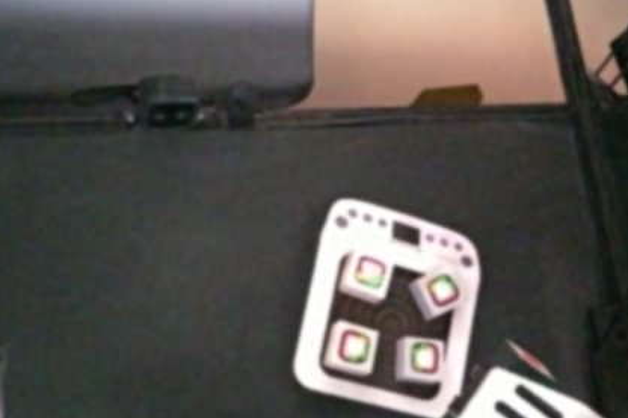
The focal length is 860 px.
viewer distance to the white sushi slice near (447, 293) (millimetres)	762
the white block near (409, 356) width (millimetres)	42
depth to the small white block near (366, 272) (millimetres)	736
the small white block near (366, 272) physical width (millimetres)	41
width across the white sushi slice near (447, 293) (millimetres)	41
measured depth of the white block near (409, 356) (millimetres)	737
